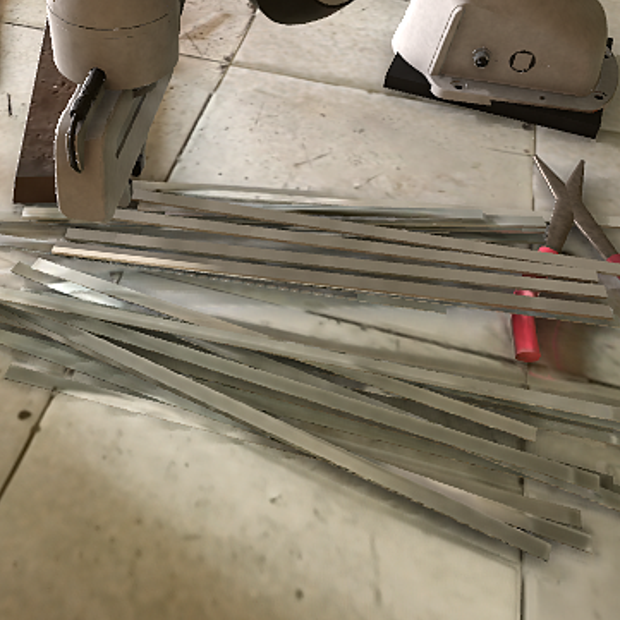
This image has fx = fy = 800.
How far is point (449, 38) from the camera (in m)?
0.754
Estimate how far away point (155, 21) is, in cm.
51.0
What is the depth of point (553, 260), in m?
0.616
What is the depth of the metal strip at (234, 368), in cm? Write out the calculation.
Physical size ≈ 39.0 cm
Edges: (33, 305), (599, 483)
Size in the image = √((599 - 33)² + (483 - 305)²) = 593 px
Depth = focal length × physical size / size in the image = 800 × 39.0 / 593 = 52.6 cm
